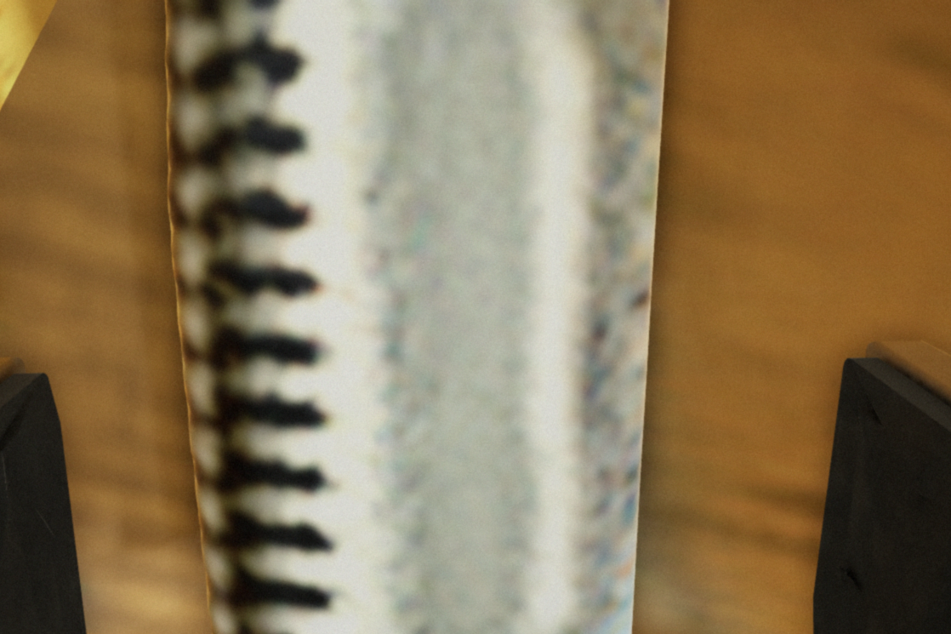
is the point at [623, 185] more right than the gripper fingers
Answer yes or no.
Yes.
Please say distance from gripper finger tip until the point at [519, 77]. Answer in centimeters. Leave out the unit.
3.2
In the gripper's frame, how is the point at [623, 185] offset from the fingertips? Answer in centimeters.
1.2 to the right; 2.3 up; 0.5 forward
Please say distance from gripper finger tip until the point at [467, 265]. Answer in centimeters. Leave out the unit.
1.8
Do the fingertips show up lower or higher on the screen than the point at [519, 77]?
Lower.
